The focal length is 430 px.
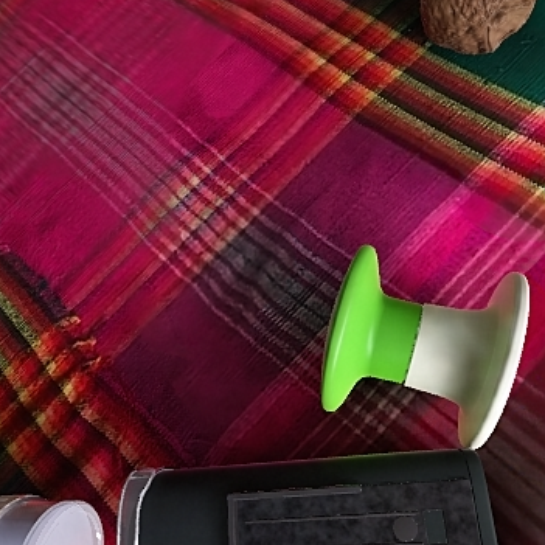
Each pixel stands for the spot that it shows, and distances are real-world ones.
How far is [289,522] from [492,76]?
132mm

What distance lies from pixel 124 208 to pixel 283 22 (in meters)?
0.079

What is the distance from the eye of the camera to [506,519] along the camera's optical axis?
0.081 metres

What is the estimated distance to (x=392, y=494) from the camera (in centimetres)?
6.8

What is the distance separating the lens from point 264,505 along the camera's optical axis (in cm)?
7.2

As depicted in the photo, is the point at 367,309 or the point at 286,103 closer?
the point at 367,309

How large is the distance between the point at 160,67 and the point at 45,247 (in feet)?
0.234

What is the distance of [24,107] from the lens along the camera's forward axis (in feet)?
0.554

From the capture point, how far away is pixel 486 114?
12.9cm

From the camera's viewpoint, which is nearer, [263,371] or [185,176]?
[263,371]

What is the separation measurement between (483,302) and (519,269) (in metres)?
0.012

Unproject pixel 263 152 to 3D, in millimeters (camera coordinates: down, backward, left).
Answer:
(-33, -139, 2)

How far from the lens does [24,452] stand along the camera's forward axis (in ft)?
0.360

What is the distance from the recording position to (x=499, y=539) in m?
0.080

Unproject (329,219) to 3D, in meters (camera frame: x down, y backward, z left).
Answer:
(-0.012, -0.124, -0.016)

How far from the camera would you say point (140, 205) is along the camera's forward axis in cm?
13.9

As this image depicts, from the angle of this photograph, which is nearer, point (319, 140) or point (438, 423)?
point (438, 423)
